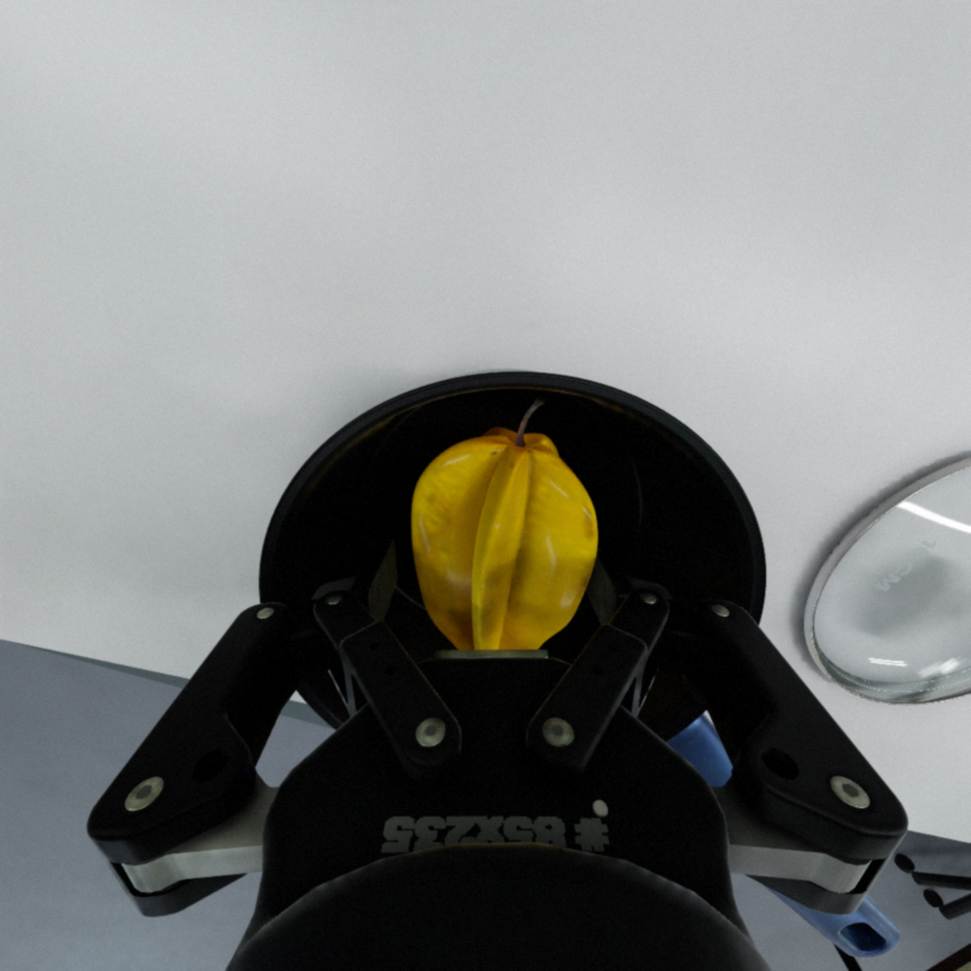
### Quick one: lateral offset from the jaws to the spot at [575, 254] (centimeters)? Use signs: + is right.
3.7

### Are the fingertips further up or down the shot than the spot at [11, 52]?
down

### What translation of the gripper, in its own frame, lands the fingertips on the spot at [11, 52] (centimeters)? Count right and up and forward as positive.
-17.9, 18.8, 4.0

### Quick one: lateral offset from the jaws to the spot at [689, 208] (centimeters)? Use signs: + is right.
8.4

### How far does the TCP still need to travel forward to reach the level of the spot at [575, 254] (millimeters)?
40

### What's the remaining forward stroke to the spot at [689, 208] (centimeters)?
4.0

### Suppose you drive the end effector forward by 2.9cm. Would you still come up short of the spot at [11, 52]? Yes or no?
yes

